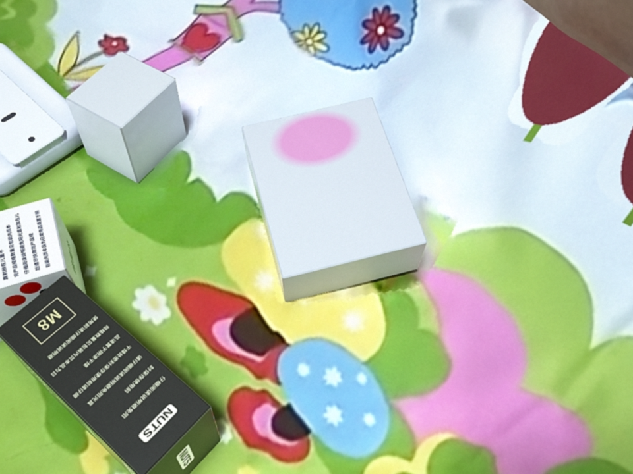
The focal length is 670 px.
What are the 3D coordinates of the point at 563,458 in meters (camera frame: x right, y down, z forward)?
(0.099, 0.089, 0.270)

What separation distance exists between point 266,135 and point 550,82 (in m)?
0.13

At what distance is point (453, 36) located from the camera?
0.34 meters

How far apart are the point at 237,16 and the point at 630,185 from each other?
243mm

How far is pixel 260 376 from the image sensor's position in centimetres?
28.7

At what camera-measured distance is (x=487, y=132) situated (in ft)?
1.07

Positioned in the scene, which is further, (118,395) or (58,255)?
(58,255)

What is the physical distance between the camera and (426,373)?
29.0 cm

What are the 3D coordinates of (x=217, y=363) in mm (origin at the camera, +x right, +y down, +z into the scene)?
(-43, 55, 290)

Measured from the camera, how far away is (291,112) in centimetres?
37.6

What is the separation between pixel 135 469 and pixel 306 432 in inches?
2.99

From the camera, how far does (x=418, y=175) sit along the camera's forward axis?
0.34m

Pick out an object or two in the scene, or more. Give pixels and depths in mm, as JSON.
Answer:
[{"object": "white flat box", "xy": [368, 213], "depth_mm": 293}, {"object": "black box", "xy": [85, 345], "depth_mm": 250}, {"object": "plain white box", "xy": [128, 130], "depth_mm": 314}, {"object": "white rounded slab", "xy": [8, 145], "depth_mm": 328}]

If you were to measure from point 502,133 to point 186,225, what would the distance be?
16.0 centimetres

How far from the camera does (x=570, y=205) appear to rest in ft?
0.99

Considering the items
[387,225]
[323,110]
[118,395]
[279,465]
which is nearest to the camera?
[118,395]

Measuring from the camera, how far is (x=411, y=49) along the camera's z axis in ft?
1.19

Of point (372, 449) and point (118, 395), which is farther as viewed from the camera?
point (372, 449)
